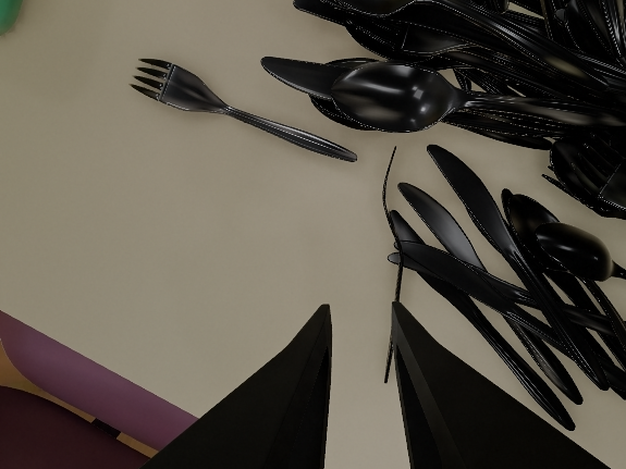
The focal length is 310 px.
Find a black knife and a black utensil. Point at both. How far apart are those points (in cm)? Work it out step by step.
Black knife: at (462, 278), depth ≈ 18.8 cm
Black utensil: at (479, 51), depth ≈ 14.7 cm
Difference in the image plane ≈ 11.2 cm
Depth difference = 18.8 − 14.7 = 4.1 cm
Total distance = √(difference in the image plane² + depth difference²) = √(11.2² + 4.1²) = 11.9 cm
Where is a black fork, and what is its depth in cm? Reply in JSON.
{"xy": [388, 216], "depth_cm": 17.0}
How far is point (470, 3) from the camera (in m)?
0.13
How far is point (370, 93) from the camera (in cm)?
14.1
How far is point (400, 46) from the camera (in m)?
0.15
